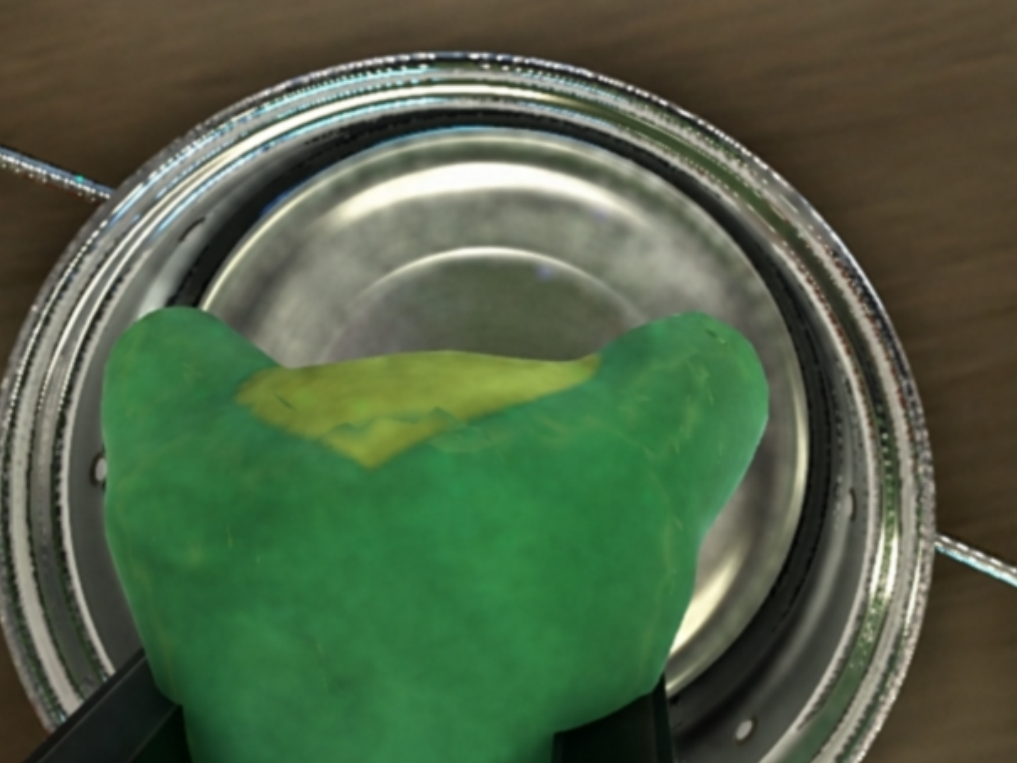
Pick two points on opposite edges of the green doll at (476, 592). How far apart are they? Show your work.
Real size ≈ 3.8 cm
Endpoints: (122, 589), (692, 594)
Size in pixels = sqrt((692 - 122)^2 + (594 - 589)^2) = 570 px
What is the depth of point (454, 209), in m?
0.14
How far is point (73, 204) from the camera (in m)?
0.14
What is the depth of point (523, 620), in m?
0.07
